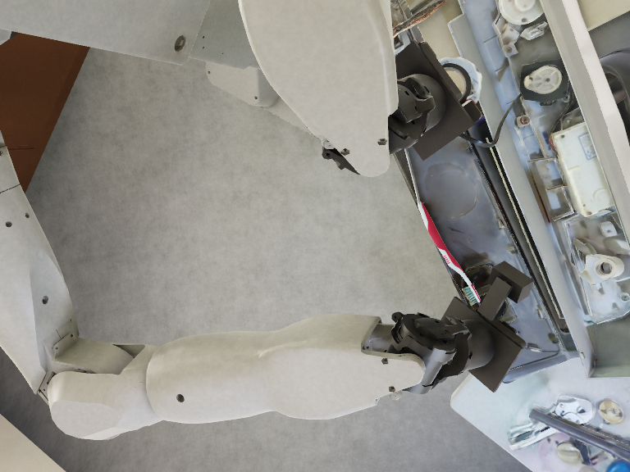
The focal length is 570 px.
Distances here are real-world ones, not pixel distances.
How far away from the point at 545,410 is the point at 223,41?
1037 mm

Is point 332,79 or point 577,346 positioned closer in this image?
point 332,79

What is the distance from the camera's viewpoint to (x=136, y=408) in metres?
0.679

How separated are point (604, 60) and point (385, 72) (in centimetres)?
61.6

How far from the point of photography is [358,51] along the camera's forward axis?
37.3 centimetres

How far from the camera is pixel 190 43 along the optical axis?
84.9 cm

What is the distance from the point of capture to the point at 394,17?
81.8cm

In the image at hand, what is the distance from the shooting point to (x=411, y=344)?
0.565 m

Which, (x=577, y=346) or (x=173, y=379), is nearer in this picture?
(x=173, y=379)

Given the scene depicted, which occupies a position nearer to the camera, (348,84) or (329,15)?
(329,15)

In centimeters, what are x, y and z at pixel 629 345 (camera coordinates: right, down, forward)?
(42.9, 14.9, 77.5)

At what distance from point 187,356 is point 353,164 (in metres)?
0.337

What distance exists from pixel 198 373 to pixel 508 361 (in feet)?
1.159

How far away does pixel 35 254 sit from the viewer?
69.5cm

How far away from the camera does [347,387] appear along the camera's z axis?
0.583 meters

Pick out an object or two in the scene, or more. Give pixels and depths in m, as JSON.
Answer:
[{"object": "cream oval disc", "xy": [571, 452], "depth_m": 1.257}, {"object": "flat cable", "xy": [467, 138], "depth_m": 0.710}, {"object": "round tan cap", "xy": [613, 415], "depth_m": 1.222}]

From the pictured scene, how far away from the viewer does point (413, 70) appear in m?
0.567

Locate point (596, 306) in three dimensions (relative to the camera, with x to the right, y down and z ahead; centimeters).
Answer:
(39.2, 9.8, 79.0)
